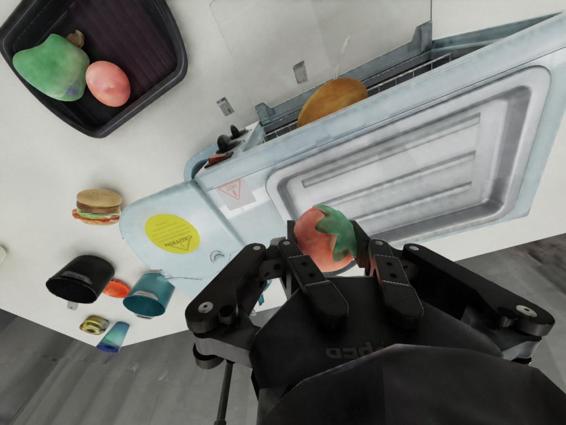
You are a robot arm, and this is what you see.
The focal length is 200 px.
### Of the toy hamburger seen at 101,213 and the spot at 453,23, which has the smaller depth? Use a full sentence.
Between the toy hamburger seen at 101,213 and the spot at 453,23, the one that comes first in depth is the spot at 453,23.

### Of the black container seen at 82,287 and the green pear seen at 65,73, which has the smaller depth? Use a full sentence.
Between the black container seen at 82,287 and the green pear seen at 65,73, the one that comes first in depth is the green pear.

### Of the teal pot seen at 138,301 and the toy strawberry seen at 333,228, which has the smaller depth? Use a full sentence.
Between the teal pot seen at 138,301 and the toy strawberry seen at 333,228, the one that comes first in depth is the toy strawberry.

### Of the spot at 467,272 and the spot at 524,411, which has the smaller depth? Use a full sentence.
Between the spot at 467,272 and the spot at 524,411, the one that comes first in depth is the spot at 524,411.

